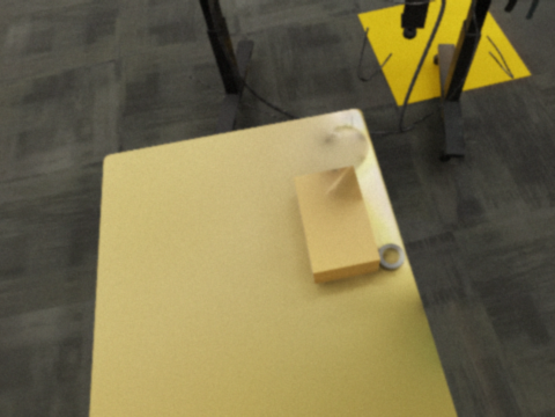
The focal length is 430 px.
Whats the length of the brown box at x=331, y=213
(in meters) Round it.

0.22 m or so.

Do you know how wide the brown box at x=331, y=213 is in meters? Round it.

Somewhere near 0.13 m.

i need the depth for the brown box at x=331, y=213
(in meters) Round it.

Estimated at 0.83 m.

